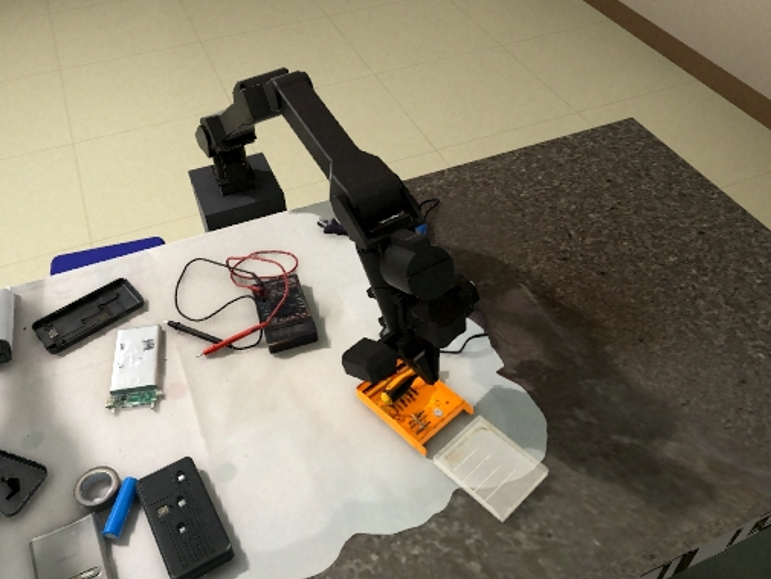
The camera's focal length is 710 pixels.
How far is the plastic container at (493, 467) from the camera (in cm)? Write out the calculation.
True size ≈ 11.4 cm
Opposite edges: (456, 436), (526, 496)
Size in pixels = √((526 - 456)² + (496 - 436)²) = 92 px
Distance from the camera = focal length · true size / size in pixels = 710 · 11.4 / 92 = 88.0 cm
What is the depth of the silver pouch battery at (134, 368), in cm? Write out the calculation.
True size ≈ 6.1 cm
Opposite edges: (113, 369), (158, 368)
Size in pixels = √((158 - 113)² + (369 - 368)²) = 45 px
Distance from the camera = focal length · true size / size in pixels = 710 · 6.1 / 45 = 96.2 cm
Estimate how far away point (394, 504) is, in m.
0.828
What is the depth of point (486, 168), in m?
1.290
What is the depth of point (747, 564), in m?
1.234
